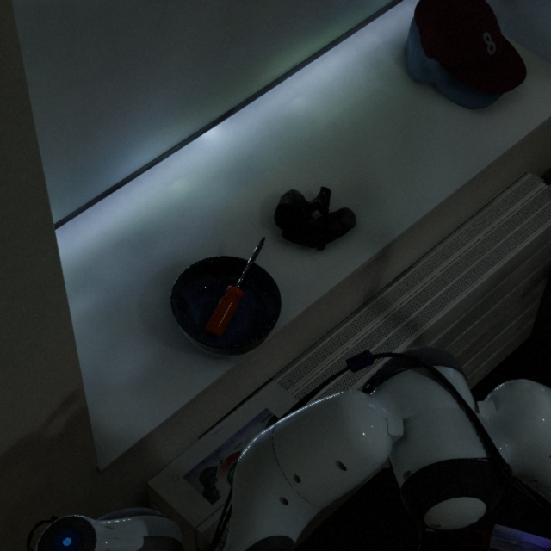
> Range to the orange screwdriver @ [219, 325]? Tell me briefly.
2.18 m, roughly.
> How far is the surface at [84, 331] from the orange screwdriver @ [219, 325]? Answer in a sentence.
My estimate is 0.23 m.
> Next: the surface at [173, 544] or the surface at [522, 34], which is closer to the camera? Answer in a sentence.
The closer one is the surface at [173, 544].
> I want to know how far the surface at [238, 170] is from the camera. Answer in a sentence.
It's 2.45 m away.
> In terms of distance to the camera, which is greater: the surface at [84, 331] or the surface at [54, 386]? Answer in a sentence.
The surface at [84, 331] is farther.
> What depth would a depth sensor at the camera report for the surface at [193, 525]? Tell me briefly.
About 2.19 m from the camera.
